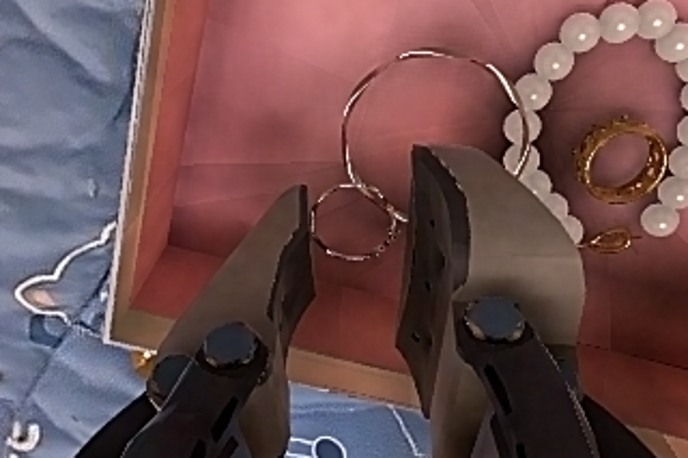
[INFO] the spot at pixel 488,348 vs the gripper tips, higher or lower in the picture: Lower.
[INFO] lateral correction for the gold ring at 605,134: Right.
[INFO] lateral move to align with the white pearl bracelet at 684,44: Right 8 cm.
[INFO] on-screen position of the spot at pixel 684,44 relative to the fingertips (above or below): Above.
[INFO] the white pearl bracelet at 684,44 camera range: 15 cm.
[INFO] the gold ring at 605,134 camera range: 16 cm.
